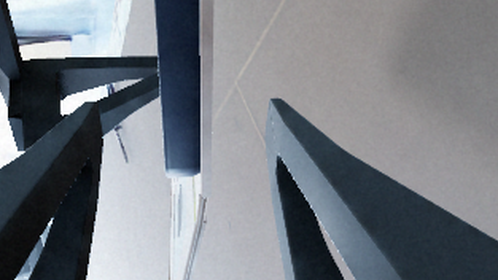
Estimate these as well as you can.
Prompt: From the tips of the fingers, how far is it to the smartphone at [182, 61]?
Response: 1.5 centimeters

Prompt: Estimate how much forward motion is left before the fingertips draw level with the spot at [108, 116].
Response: 5.0 centimeters

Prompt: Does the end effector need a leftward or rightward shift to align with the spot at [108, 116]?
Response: left

